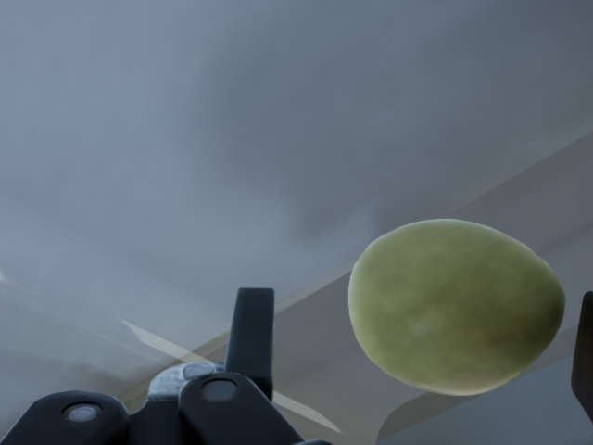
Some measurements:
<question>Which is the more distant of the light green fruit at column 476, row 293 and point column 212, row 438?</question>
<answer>light green fruit at column 476, row 293</answer>
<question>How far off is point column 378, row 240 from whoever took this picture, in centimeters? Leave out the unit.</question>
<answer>16.8</answer>
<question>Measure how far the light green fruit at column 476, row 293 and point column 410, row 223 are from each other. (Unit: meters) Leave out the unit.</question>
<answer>0.022</answer>
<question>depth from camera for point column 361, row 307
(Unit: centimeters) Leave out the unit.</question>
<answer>16.4</answer>
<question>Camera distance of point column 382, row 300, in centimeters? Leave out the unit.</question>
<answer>15.9</answer>
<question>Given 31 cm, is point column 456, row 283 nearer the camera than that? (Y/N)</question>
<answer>Y</answer>
